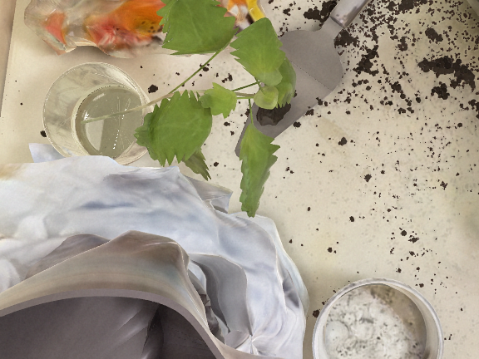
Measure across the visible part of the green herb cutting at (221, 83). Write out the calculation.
Actual size ≈ 10.4 cm
Edges: (177, 161), (259, 19)
Apparent size = √((259 - 177)² + (161 - 19)²) = 164 px
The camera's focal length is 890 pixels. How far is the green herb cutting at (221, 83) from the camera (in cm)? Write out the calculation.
Distance = focal length × actual size / apparent size = 890 × 10.4 / 164 = 56.4 cm
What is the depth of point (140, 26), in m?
0.749
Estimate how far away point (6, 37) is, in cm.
74.1
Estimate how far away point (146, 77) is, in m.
0.750
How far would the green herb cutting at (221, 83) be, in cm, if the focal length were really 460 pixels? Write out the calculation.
Distance = focal length × actual size / apparent size = 460 × 10.4 / 164 = 29.2 cm
